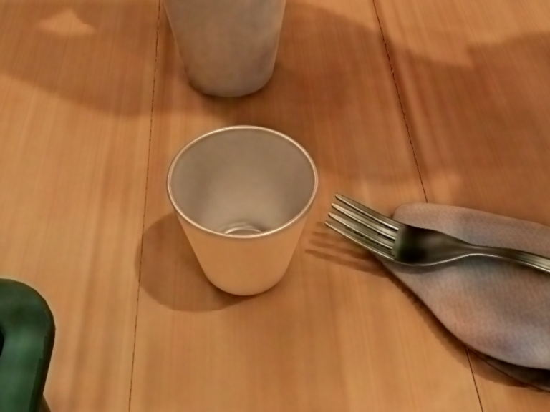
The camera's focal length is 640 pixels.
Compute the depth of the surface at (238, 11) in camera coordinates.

13.8 inches.

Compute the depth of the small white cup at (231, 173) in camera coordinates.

12.6 inches.

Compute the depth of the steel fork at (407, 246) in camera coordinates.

12.7 inches.

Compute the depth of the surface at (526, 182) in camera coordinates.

14.6 inches.

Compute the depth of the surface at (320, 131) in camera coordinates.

15.6 inches.

